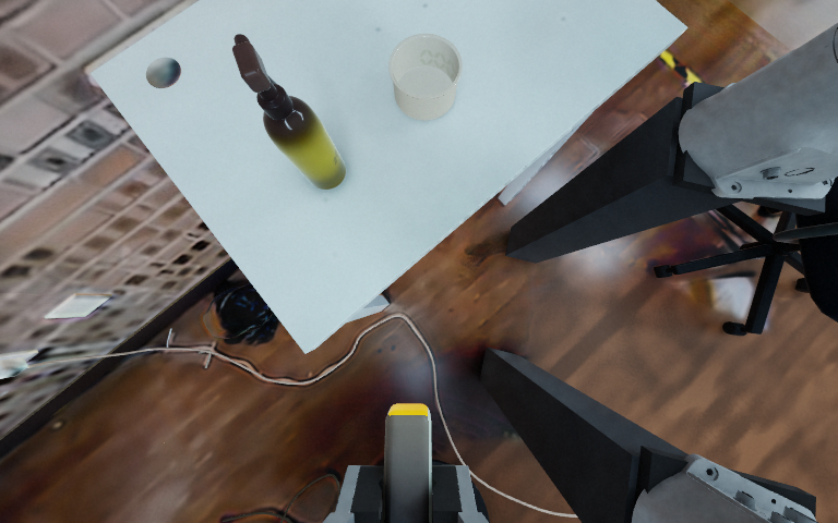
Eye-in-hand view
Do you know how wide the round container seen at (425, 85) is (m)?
0.099 m or so.
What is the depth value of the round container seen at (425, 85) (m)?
Roughly 0.418 m.
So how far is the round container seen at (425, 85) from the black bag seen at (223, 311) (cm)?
That's roughly 112.2 cm.
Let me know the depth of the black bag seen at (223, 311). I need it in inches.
Maybe 40.7 in.
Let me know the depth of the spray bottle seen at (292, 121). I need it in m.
0.267 m, roughly.
